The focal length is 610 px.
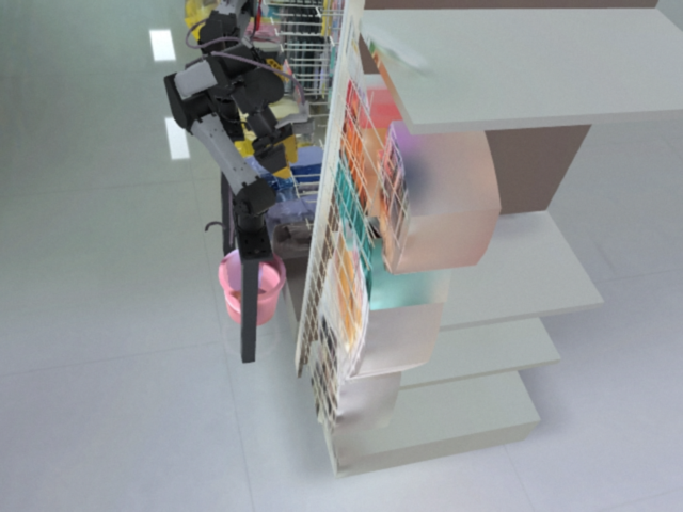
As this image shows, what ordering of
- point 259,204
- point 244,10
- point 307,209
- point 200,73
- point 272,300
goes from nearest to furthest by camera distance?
point 200,73, point 259,204, point 244,10, point 272,300, point 307,209

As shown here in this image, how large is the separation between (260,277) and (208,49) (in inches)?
35.18

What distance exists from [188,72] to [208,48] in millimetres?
163

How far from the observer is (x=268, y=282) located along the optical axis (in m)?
2.147

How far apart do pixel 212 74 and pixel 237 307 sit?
93.7 centimetres

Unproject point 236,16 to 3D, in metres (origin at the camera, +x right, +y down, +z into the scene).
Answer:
(-0.272, -0.619, 1.569)

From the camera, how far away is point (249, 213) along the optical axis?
4.659 feet

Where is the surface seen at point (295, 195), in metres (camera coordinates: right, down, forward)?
(-0.170, -0.221, 2.230)

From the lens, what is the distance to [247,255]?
1.466 m

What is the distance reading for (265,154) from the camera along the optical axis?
1.250m

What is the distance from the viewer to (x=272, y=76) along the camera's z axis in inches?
46.57

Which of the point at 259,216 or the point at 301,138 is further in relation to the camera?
the point at 301,138

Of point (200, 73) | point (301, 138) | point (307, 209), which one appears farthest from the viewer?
point (301, 138)

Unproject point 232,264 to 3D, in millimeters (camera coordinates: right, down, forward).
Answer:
(-371, 27, 2057)

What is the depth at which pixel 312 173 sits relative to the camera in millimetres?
2275

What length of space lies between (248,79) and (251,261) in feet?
1.505

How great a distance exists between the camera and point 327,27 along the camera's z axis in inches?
67.47

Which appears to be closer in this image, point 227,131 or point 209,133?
point 209,133

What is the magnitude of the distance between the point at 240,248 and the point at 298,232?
600 millimetres

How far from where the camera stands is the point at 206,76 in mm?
1286

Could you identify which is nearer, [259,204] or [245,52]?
[245,52]

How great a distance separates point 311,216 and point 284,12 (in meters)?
0.678

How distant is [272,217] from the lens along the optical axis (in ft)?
6.924
